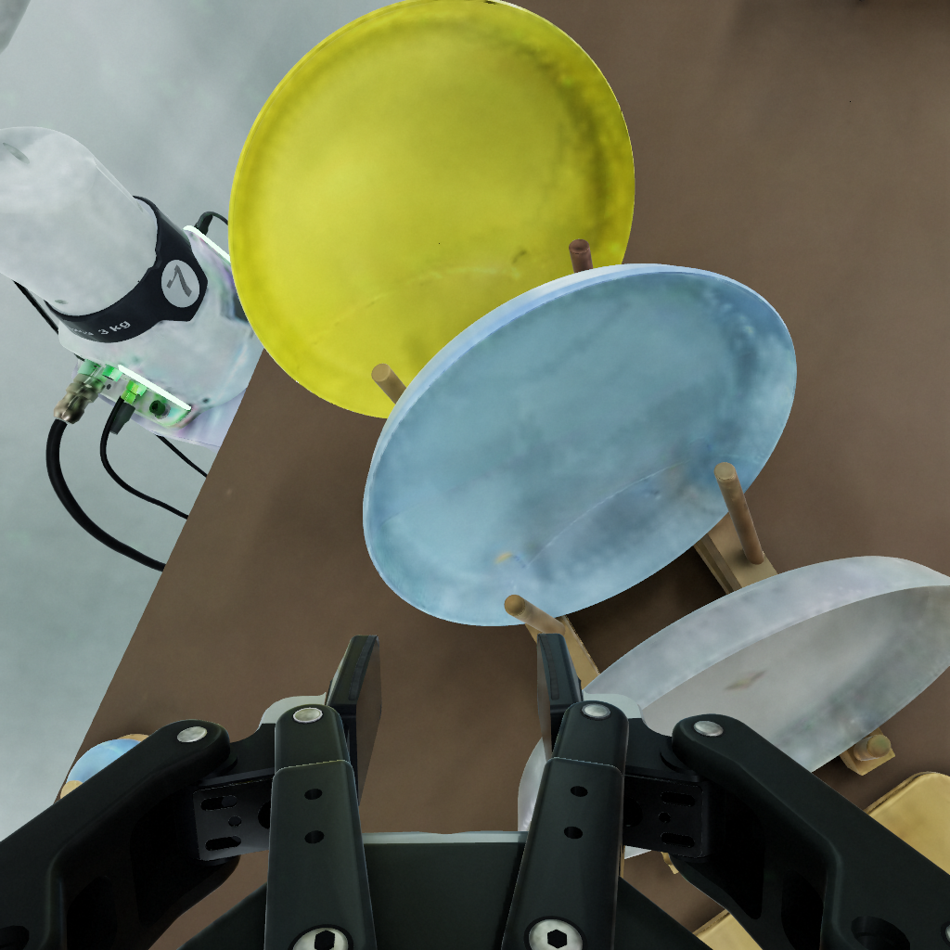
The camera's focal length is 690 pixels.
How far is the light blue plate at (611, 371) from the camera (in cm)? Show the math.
Real size ≈ 18.2 cm
Opposite edges: (377, 572), (773, 308)
Size in pixels = √((773 − 377)² + (572 − 308)²) = 476 px
Depth = focal length × real size / size in pixels = 690 × 18.2 / 476 = 26.4 cm
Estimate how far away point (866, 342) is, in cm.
40.1
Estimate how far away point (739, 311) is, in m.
0.262
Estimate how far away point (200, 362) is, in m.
0.610
